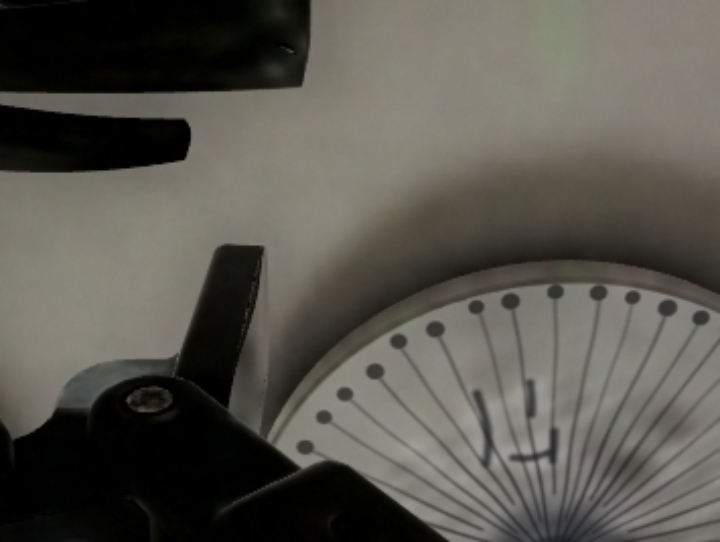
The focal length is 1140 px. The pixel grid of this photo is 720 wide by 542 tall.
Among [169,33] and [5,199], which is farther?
[5,199]

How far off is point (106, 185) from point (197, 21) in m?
0.066

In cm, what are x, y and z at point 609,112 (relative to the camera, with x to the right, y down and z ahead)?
(3.7, -2.3, 16.6)

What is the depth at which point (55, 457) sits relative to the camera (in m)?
0.112

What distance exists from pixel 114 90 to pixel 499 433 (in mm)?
92

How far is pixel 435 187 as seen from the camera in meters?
0.172

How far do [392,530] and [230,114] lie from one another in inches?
3.63

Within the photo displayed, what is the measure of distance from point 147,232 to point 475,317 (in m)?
0.052

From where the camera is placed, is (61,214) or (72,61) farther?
(61,214)

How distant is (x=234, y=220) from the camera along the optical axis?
0.572 feet

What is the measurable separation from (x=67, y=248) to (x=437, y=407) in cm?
6.2

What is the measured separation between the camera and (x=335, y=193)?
172mm

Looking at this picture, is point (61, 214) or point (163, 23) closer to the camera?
point (163, 23)

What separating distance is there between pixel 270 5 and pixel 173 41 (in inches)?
0.41

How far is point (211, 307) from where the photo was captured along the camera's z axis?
5.25 inches

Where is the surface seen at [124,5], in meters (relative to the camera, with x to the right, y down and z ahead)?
(-0.023, -0.026, 0.109)

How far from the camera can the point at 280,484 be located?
94 millimetres

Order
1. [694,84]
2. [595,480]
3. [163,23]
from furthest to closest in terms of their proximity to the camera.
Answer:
1. [595,480]
2. [694,84]
3. [163,23]

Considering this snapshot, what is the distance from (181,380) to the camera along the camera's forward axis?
4.50 inches

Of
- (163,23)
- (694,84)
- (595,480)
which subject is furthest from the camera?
(595,480)

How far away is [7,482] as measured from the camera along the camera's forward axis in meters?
0.105

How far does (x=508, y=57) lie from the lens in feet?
0.534

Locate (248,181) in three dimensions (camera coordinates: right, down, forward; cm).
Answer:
(-1.7, -1.4, 17.2)
